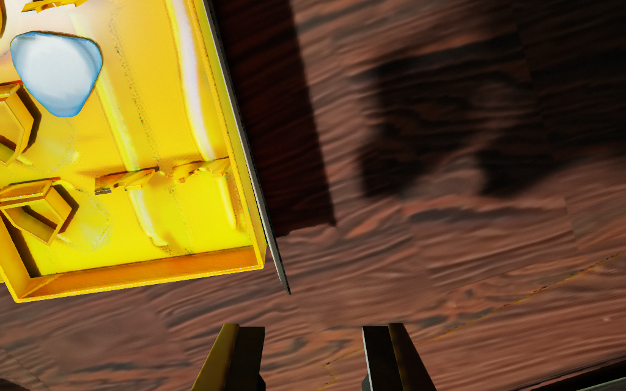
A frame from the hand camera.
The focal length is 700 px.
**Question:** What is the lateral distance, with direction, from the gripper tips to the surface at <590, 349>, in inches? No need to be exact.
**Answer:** 5 to the right

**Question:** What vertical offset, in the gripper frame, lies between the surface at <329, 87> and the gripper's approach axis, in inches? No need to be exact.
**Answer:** 3 up

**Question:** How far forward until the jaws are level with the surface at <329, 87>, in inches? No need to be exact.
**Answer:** 3

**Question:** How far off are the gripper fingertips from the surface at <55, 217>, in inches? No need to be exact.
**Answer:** 5

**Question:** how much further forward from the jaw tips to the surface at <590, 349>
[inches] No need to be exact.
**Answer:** 4

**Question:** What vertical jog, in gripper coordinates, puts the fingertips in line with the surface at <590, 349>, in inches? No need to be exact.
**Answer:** 2 down

